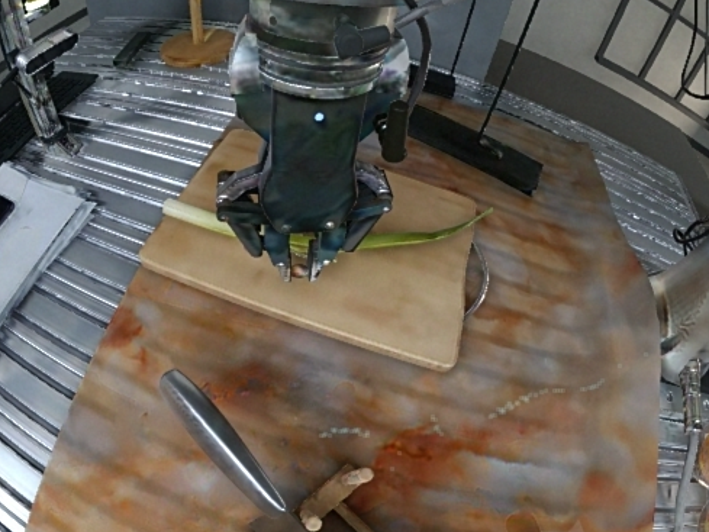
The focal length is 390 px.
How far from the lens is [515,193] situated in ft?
1.730

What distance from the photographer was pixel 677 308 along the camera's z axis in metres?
0.340

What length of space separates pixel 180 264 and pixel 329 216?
196 millimetres

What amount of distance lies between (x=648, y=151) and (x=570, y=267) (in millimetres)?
751

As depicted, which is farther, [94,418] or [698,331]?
[698,331]

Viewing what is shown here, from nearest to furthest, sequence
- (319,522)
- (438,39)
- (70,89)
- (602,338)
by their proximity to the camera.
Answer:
(319,522) < (602,338) < (70,89) < (438,39)

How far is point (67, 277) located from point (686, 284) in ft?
2.267

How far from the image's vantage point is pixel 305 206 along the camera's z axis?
23.6 cm

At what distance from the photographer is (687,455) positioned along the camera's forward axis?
11.26 inches

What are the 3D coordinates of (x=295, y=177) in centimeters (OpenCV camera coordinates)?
(-3.3, -5.0, 21.5)

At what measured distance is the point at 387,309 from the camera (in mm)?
373

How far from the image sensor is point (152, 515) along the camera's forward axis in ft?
0.805

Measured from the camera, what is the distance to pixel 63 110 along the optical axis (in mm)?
501

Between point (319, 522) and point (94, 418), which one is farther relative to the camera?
point (94, 418)

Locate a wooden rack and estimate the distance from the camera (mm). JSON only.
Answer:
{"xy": [313, 510], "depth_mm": 262}

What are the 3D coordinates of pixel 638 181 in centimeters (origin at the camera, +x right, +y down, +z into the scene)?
(58.1, -16.4, 63.9)

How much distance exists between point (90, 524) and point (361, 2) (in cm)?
40.1

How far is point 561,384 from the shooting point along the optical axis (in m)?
0.366
